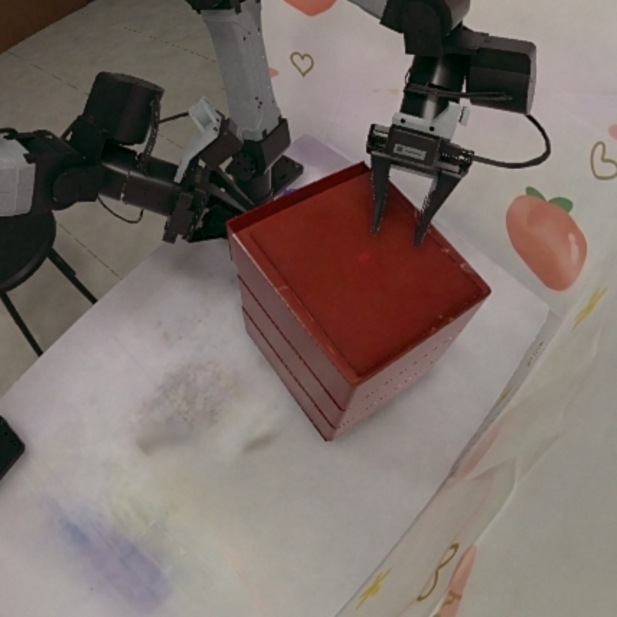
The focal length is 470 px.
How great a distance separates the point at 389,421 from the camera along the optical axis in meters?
0.583

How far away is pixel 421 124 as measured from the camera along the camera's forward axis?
346mm

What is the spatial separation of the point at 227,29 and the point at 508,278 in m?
0.556

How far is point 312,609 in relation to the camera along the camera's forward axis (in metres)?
0.464

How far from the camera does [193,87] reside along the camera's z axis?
6.891 feet

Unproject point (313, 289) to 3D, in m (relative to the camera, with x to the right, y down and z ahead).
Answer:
(0.005, -0.018, 0.422)

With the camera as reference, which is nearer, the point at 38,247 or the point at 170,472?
the point at 170,472

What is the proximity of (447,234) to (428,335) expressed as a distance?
39.0 centimetres

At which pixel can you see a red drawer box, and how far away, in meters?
[364, 339], 0.399 meters

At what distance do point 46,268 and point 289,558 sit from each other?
148.0cm

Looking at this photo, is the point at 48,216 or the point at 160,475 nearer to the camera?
the point at 160,475

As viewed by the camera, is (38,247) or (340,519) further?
(38,247)

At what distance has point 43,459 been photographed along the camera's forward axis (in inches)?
20.87

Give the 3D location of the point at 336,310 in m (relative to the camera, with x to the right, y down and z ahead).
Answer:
(0.025, 0.002, 0.412)

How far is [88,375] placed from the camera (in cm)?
59.3

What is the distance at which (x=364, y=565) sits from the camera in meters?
0.491

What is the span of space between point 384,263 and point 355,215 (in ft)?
0.209

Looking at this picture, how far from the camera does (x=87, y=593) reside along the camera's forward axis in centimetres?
45.2
